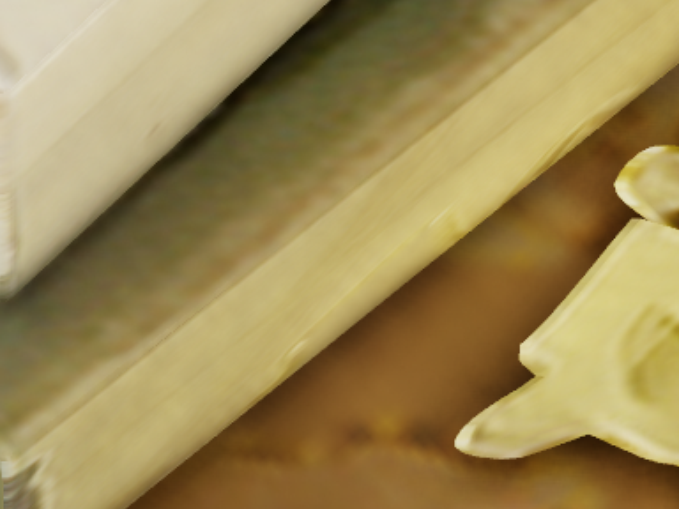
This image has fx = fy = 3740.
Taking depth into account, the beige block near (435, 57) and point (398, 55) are 0.4cm apart.
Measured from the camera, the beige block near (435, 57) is 41.4cm away.
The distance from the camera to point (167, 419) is 42.8cm.
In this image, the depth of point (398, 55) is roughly 41.4cm.
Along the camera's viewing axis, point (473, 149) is 43.2cm out.
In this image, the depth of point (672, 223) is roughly 46.0cm.
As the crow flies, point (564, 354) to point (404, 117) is 3.9cm.
